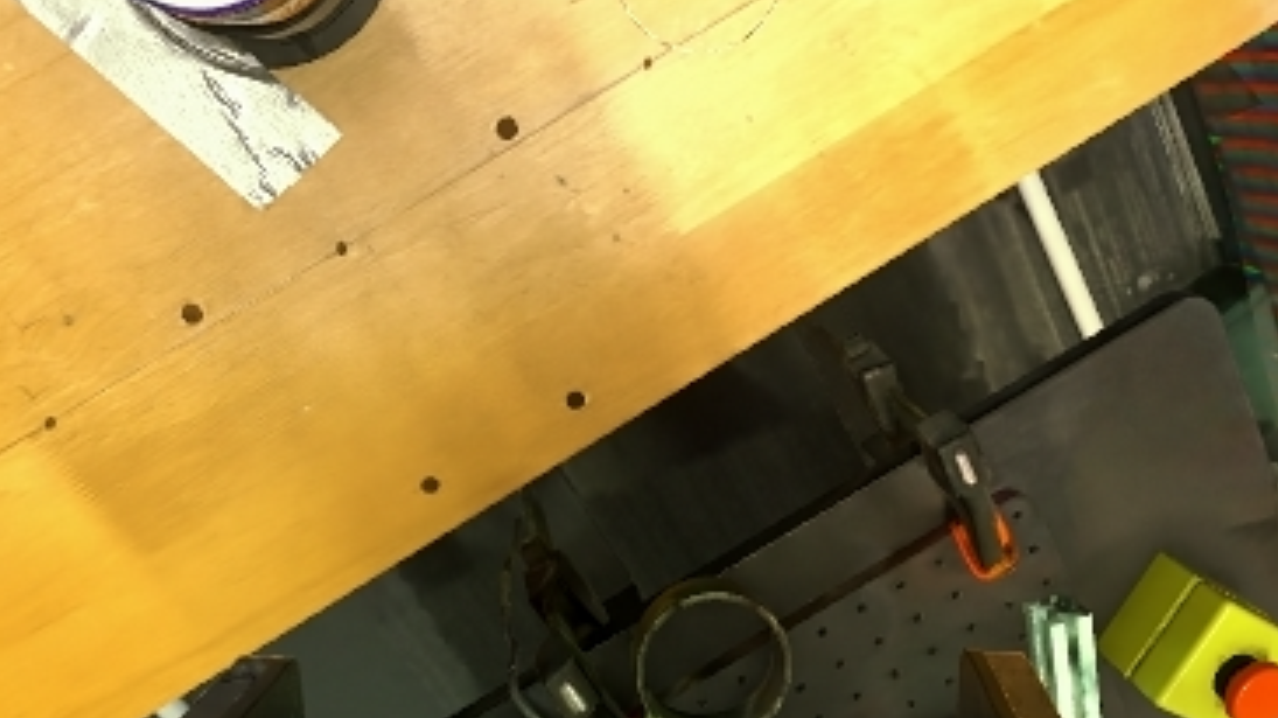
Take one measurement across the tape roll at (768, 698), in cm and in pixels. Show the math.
True span ≈ 8.5 cm
Edges: (631, 660), (791, 660)
Apparent span = 791 - 631 = 160 px
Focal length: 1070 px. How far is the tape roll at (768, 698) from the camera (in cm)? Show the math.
Depth = focal length * true span / apparent span = 1070 * 8.5 / 160 = 56.8 cm
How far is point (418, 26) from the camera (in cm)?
45.3
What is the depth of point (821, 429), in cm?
153.1
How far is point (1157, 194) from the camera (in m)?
1.54
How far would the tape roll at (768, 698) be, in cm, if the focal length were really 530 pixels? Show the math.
Depth = focal length * true span / apparent span = 530 * 8.5 / 160 = 28.2 cm
